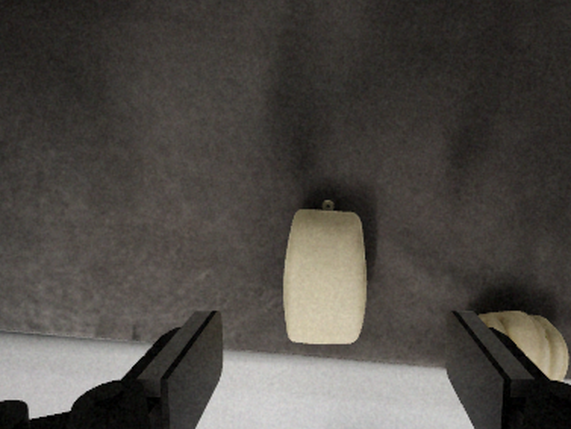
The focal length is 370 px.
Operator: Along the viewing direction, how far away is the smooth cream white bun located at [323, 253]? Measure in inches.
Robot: 6.2in.
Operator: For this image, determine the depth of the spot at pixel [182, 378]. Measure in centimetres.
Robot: 9.1cm.
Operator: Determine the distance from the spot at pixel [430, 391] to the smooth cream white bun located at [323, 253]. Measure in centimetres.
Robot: 11.3cm.
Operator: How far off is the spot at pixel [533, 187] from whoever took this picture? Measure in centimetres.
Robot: 17.8cm.
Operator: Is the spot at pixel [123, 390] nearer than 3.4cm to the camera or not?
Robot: No.
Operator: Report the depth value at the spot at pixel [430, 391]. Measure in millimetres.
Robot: 202mm.
